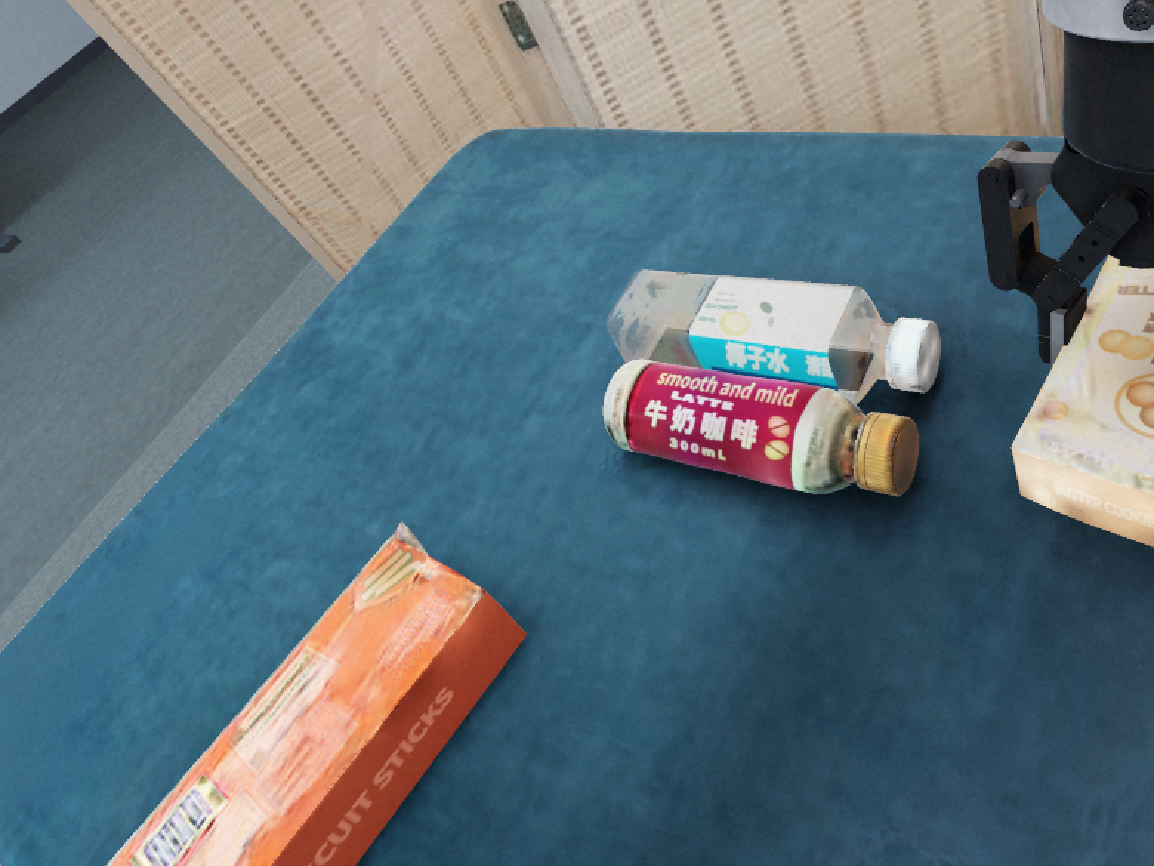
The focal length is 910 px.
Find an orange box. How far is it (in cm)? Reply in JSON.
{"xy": [244, 848], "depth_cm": 42.9}
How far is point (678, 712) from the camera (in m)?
0.44
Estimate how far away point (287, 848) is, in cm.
42.2
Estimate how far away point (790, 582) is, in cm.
46.6
